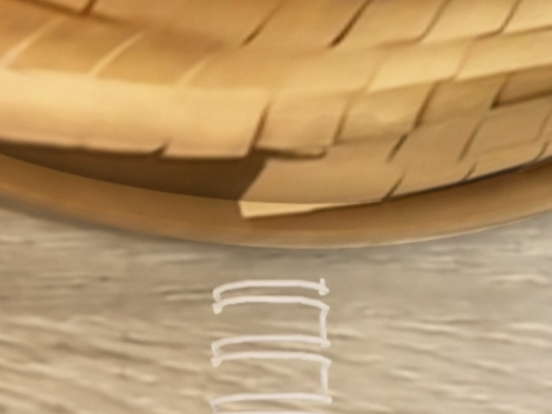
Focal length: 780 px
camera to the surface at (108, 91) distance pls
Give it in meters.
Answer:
Somewhere near 0.156 m.
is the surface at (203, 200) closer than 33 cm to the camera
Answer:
yes
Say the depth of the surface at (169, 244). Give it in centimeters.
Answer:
The surface at (169, 244) sits about 19.5 cm away.
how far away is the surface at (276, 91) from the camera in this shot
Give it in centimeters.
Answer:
It's roughly 15.4 cm from the lens.
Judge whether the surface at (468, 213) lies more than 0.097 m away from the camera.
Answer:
yes
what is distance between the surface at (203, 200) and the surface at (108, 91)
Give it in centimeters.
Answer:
Around 4.0 cm, point to point.
